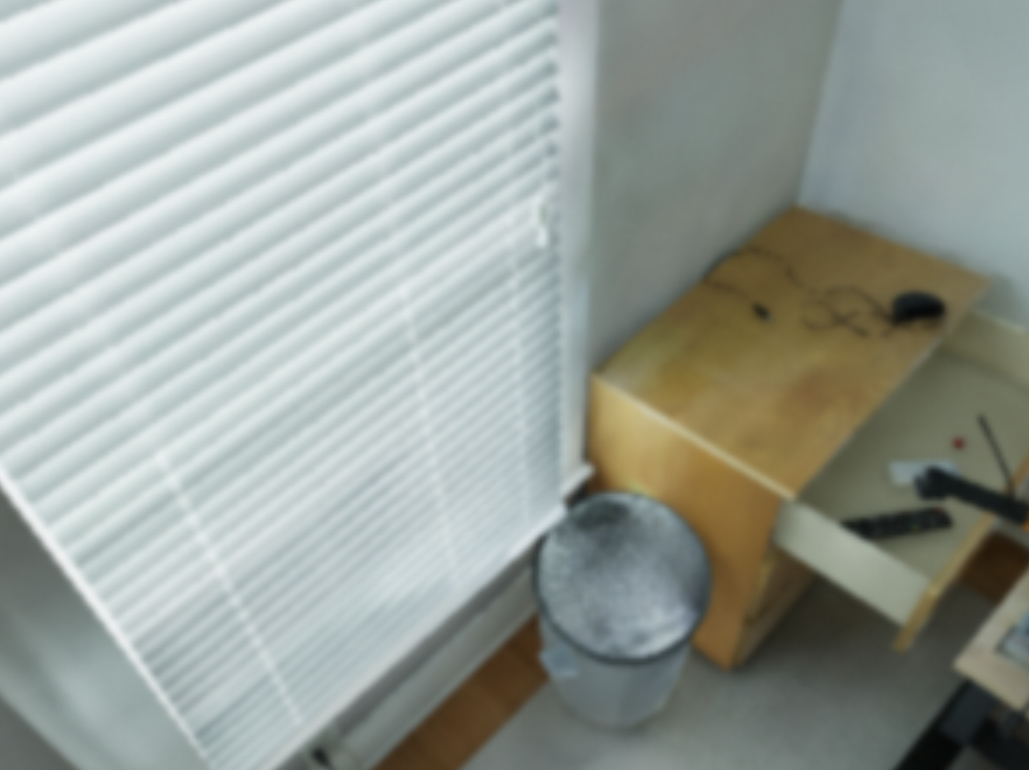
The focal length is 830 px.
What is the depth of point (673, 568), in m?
1.790
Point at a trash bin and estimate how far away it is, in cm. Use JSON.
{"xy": [649, 582], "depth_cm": 178.4}
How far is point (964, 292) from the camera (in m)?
1.851
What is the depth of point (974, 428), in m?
1.839
